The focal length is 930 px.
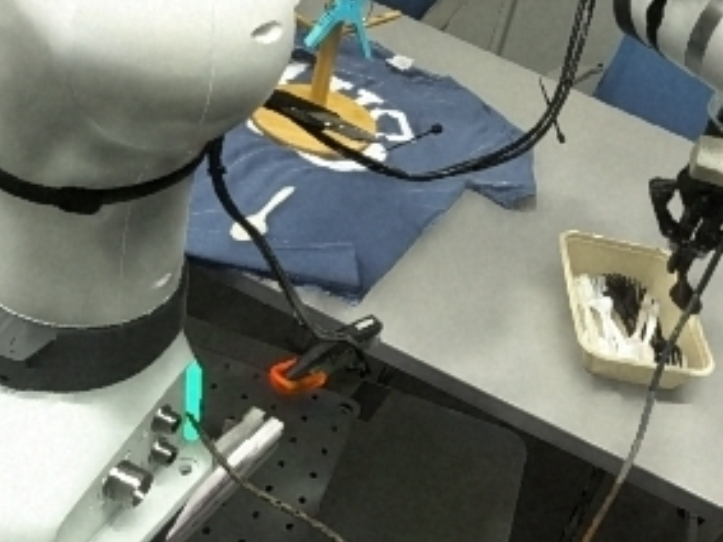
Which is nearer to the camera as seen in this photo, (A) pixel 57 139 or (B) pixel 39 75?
(B) pixel 39 75

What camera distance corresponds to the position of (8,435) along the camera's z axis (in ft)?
1.701

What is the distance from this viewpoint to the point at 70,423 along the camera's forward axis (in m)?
0.526

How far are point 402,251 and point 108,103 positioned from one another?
70.3 cm

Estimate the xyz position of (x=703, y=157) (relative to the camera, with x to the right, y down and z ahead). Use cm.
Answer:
(30.7, -10.2, 80.1)

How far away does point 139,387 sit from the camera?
0.553 meters

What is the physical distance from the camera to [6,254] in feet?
1.620

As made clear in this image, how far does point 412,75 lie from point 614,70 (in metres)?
0.553

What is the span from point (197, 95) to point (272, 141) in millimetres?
811

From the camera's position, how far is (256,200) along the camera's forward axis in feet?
3.513

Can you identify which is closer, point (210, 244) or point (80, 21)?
point (80, 21)

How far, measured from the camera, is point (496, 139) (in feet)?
4.260

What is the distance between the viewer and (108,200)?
458 millimetres

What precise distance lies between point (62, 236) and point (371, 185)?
0.696 m

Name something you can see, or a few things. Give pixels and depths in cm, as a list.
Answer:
- turquoise clip (346, 6): 109.1 cm

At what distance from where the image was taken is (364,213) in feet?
3.604

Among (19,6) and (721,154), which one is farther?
(721,154)

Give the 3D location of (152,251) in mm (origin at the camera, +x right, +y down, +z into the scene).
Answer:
(-108, -10, 507)
